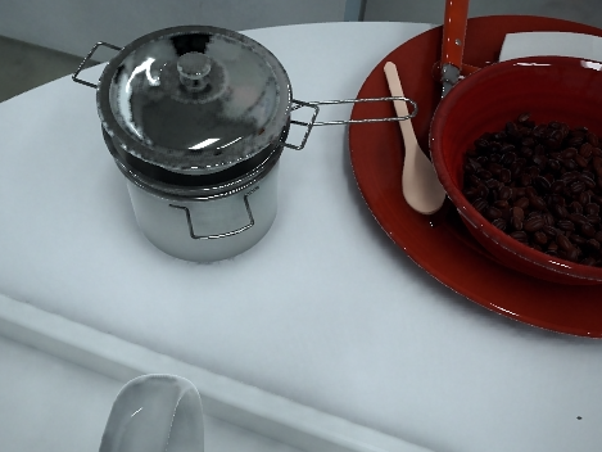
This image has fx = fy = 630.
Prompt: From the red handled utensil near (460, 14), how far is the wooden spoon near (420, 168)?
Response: 5.2 inches

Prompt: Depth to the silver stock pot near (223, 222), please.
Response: 13.5 inches

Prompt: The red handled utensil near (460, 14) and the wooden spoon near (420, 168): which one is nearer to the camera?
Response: The wooden spoon

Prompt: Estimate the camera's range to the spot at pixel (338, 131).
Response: 17.3 inches

